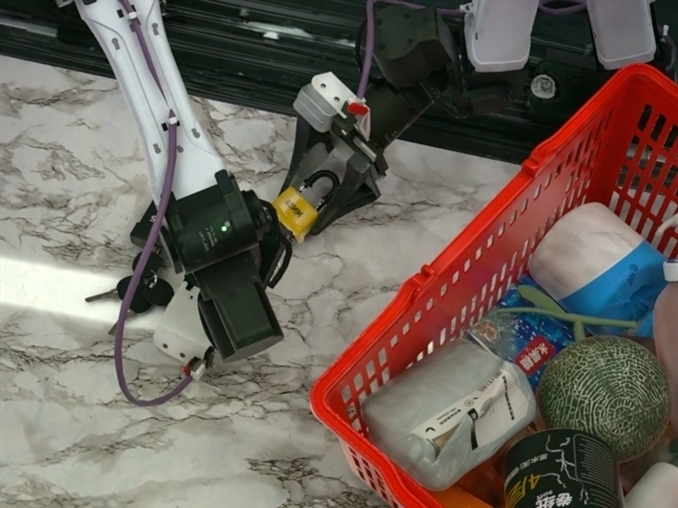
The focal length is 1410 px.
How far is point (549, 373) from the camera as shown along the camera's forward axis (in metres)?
1.28

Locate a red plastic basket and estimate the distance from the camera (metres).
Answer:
[659,88], 1.269 metres

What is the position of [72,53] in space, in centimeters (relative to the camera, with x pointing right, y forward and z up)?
(-29.0, 153.9, 21.8)

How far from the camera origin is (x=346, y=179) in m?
1.38

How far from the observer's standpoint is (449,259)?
1201 millimetres

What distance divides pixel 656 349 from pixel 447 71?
32.8 cm

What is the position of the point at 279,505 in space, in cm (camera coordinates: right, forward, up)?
(-5.7, 135.4, -24.1)

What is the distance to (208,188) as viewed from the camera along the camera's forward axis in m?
1.15

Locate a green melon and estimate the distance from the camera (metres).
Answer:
(633, 395), 1.234 metres

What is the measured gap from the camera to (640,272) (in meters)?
1.34

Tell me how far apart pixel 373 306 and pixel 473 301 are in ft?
0.33

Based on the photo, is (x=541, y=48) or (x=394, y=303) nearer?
(x=394, y=303)

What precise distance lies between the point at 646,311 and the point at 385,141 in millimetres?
309

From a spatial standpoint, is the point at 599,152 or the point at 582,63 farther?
the point at 582,63

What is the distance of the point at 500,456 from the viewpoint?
49.84 inches

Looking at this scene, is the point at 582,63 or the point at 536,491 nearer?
the point at 536,491

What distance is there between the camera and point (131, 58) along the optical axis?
112.3cm

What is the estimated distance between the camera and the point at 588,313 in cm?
134.8

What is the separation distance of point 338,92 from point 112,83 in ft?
1.06
